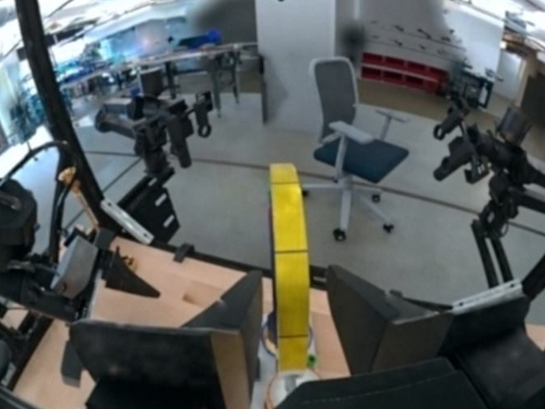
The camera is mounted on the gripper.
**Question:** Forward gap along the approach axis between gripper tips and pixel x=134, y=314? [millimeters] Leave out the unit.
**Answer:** 238

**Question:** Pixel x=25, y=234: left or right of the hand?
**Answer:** left

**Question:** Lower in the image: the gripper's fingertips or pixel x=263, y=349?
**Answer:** Pixel x=263, y=349

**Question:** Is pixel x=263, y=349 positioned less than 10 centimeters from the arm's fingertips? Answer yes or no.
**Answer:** No

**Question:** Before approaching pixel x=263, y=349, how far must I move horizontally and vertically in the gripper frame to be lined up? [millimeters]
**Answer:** 14 to the left, 220 down

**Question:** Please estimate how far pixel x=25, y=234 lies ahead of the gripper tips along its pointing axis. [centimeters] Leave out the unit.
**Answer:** 3.6

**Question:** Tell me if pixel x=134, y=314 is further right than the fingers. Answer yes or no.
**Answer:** No

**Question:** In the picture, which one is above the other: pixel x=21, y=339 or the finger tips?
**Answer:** The finger tips

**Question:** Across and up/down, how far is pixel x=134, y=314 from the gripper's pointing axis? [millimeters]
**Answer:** 245 to the left, 221 down

